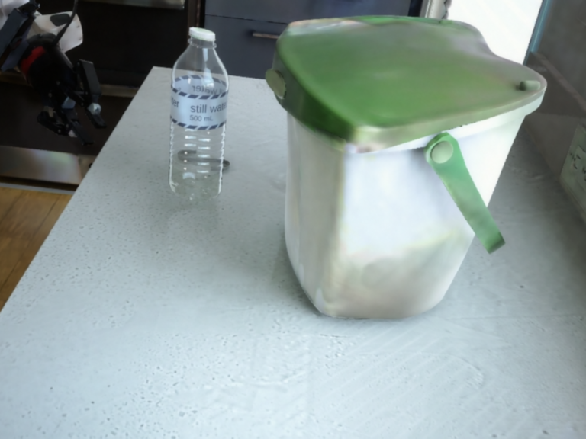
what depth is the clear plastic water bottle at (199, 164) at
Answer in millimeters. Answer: 770 millimetres.
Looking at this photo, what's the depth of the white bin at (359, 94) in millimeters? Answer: 548 millimetres.
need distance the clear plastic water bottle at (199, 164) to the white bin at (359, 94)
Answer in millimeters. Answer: 275 millimetres.
